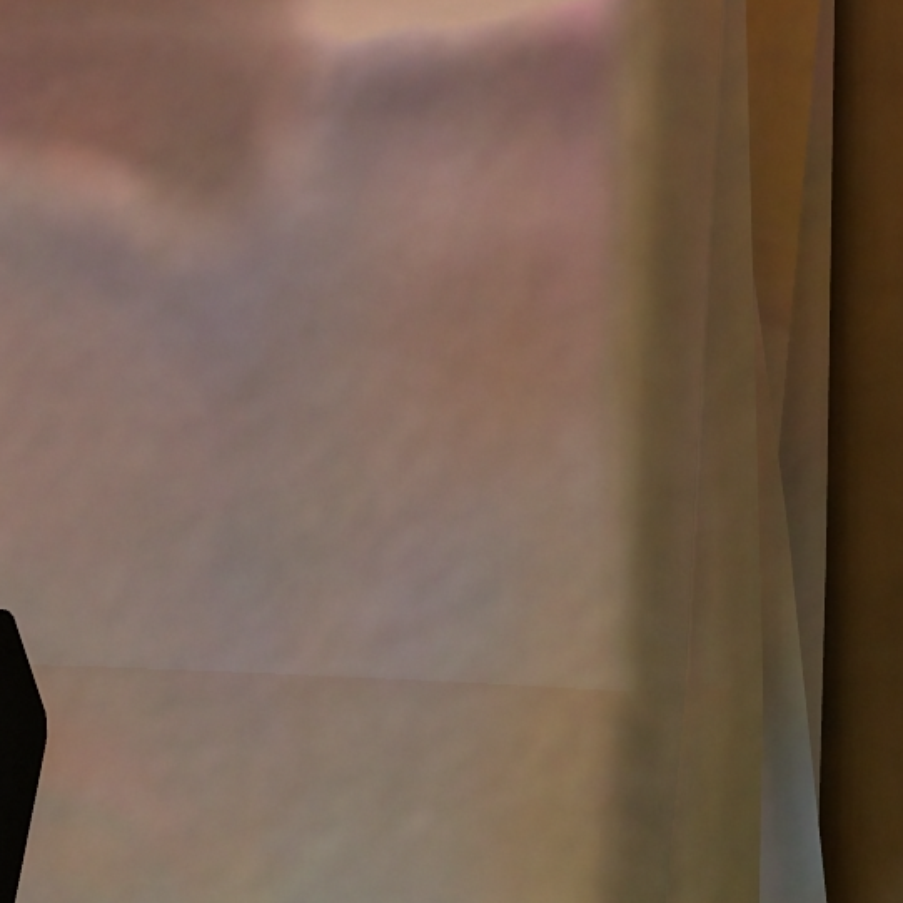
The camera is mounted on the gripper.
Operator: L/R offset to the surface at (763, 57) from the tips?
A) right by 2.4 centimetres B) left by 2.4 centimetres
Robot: A)
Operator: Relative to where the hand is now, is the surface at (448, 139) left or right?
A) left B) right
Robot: A)
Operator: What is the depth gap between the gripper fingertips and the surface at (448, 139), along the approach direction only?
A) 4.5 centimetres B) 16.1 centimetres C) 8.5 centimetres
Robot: A)
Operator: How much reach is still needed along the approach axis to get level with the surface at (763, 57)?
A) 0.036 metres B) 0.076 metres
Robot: B)
